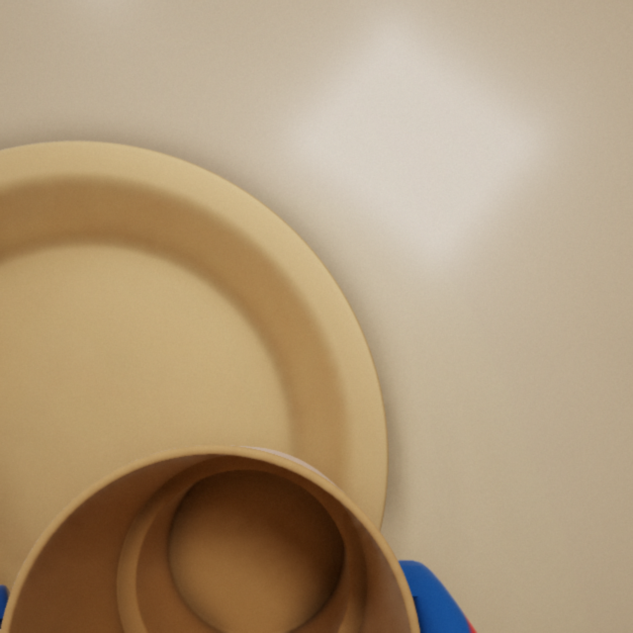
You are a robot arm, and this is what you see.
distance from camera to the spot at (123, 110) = 195 mm
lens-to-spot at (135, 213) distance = 181 mm
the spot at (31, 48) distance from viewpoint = 197 mm
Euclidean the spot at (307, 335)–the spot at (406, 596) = 97 mm
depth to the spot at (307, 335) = 176 mm
